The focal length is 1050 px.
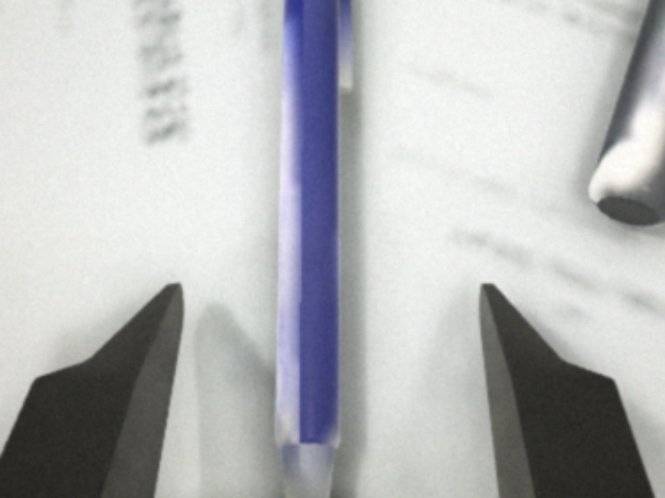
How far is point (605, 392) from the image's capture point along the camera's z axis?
0.124 metres

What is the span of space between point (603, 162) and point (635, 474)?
0.065 m

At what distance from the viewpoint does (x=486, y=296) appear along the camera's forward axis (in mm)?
152

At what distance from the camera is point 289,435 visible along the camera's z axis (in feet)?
0.497

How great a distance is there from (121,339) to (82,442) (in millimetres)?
23

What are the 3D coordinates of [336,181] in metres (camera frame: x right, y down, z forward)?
(0.001, -0.011, 0.166)

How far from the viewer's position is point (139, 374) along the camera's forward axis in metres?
0.129

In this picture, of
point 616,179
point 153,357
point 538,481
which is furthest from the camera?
point 616,179

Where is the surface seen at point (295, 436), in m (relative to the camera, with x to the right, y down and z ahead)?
(-0.005, 0.027, 0.151)

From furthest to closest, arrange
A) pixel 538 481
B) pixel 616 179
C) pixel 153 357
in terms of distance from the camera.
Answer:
1. pixel 616 179
2. pixel 153 357
3. pixel 538 481

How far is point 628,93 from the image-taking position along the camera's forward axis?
166 millimetres

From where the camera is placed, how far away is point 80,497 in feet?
0.360

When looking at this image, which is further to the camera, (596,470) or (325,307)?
(325,307)

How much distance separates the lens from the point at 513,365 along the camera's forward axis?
0.427ft

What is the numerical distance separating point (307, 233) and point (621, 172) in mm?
49

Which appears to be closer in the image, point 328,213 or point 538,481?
point 538,481

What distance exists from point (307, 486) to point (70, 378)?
4.0 cm

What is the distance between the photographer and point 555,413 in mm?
121

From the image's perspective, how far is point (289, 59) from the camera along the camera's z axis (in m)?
0.172

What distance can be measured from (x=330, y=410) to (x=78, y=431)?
0.146 ft

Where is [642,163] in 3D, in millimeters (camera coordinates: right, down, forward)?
(47, -13, 159)

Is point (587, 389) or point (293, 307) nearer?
point (587, 389)
